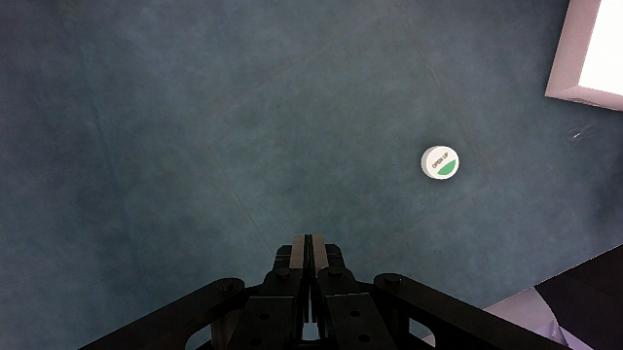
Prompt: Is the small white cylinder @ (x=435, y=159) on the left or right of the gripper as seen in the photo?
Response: right

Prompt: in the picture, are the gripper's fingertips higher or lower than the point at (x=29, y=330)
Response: higher

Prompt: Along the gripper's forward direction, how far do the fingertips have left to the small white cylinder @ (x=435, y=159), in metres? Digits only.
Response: 0.157

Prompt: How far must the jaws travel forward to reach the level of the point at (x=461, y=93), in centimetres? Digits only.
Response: 17.8

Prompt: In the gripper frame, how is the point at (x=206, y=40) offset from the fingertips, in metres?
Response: 0.093 to the left, then 0.133 up, then 0.185 forward

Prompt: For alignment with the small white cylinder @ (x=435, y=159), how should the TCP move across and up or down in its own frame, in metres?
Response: 0.118 to the right, then 0.024 up

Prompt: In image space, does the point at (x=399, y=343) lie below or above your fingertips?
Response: below

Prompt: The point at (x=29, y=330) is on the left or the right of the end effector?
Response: left

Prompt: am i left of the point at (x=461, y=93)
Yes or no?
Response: yes

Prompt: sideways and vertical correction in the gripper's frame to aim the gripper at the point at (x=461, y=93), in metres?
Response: 0.148 to the right, then 0.085 up

